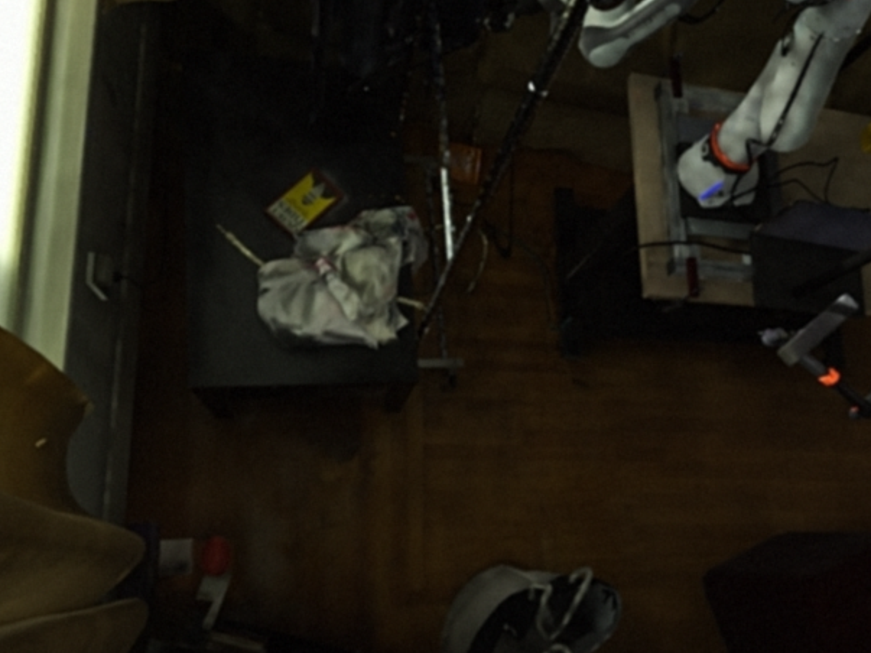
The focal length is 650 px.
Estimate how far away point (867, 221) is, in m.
1.624
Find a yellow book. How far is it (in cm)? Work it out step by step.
Pixel: (295, 204)
Opposite edges: (278, 226), (329, 181)
Span in pixels = √((329 - 278)² + (226 - 181)²) = 68 px
True span ≈ 18.6 cm
Depth = focal length · true span / span in pixels = 650 · 18.6 / 68 = 177.8 cm
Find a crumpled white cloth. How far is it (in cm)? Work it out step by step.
Pixel: (318, 285)
Opposite edges: (258, 278), (397, 278)
Span in pixels = 397 - 258 = 139 px
True span ≈ 33.9 cm
Depth = focal length · true span / span in pixels = 650 · 33.9 / 139 = 158.5 cm
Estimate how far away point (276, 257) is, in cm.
166.0
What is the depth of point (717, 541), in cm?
239.8
